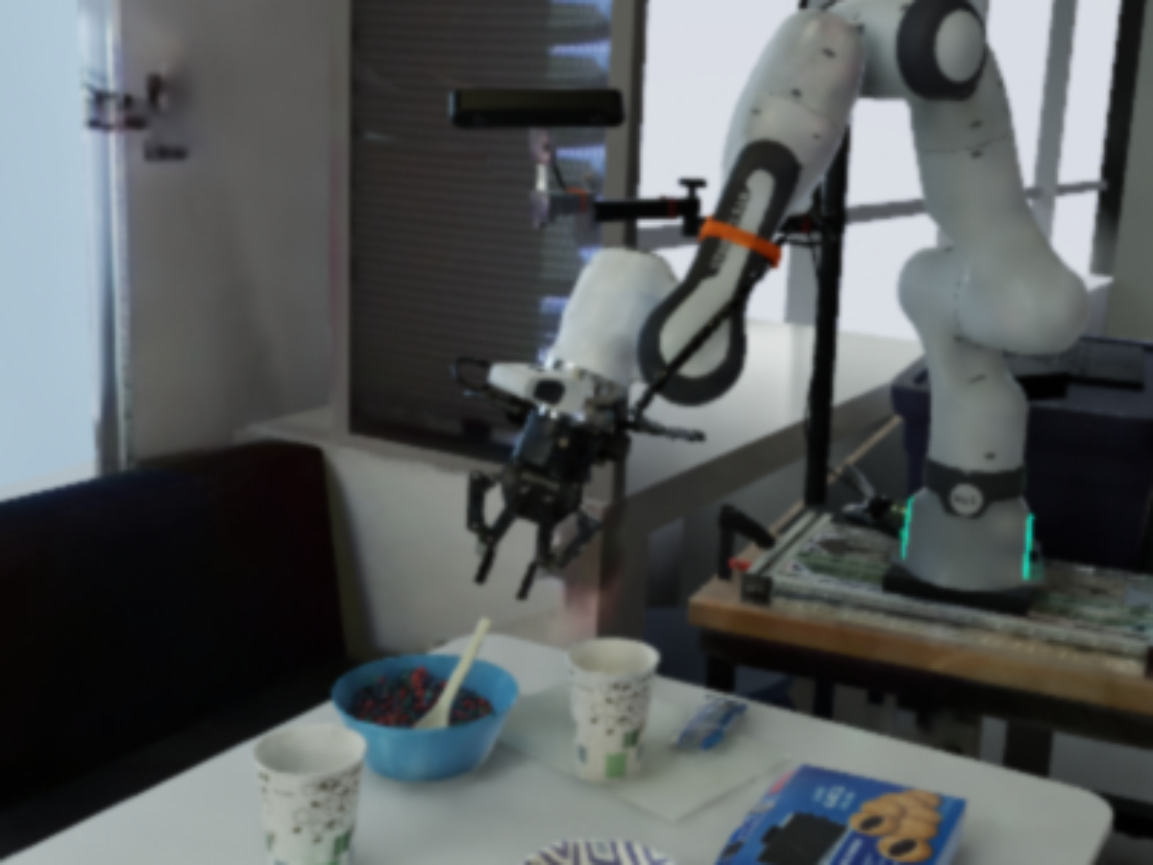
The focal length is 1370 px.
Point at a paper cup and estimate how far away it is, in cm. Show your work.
Pixel: (318, 808)
Edges: (262, 820), (360, 804)
Apparent size = sqrt((360 - 262)**2 + (820 - 804)**2) = 99 px
Real size ~ 7.3 cm
Distance from the camera = focal length * real size / apparent size = 1370 * 7.3 / 99 = 101.0 cm
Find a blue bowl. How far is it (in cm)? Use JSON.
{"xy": [387, 751], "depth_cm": 124.5}
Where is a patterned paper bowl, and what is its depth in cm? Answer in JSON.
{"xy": [609, 860], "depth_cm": 110.9}
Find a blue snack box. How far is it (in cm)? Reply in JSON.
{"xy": [791, 857], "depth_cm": 109.1}
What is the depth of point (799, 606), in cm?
165.5
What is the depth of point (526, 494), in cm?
132.1
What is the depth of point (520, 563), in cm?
196.8
